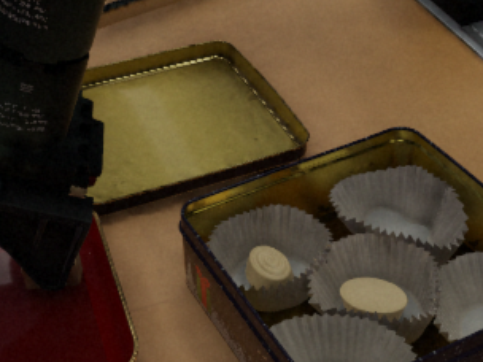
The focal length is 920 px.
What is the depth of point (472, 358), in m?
0.460
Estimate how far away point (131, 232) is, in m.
0.611
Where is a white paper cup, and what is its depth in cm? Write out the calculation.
Location: (375, 199)
Opposite edges: (340, 182), (466, 231)
Size in pixels = sqrt((466 - 340)^2 + (231 - 182)^2) = 135 px
Physical size ≈ 8.6 cm
Distance = focal length * physical size / size in pixels = 920 * 8.6 / 135 = 58.6 cm
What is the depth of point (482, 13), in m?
0.816
